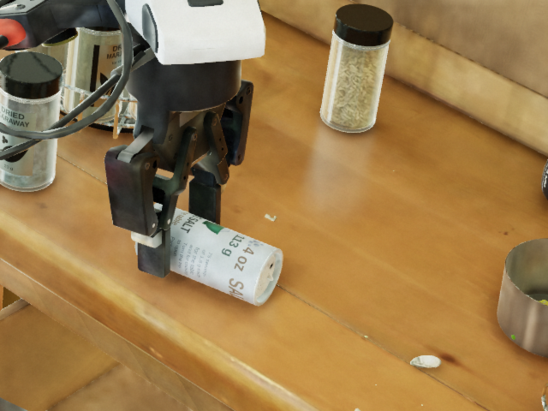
the spice jar at (339,102) further than 3.3 metres from cam No
Distance of the point at (455,290) from camera < 0.64 metres? No
The point at (175,179) is how far from the camera, in metres? No need to be exact. About 1.2 metres
Please compare the point at (472,59) and the point at (139,237) and say which is nearer to the camera. The point at (139,237)
Please tell me the depth of the point at (500,259) as seen from the camera. Use metres. No need to be exact. About 1.3 metres
How far away does the point at (443,245) sit from the point where this was shot, in metres? No need to be exact. About 1.3 metres
Looking at this photo, what's the depth of the point at (265,269), in metres? No need to be exact. About 1.2 metres
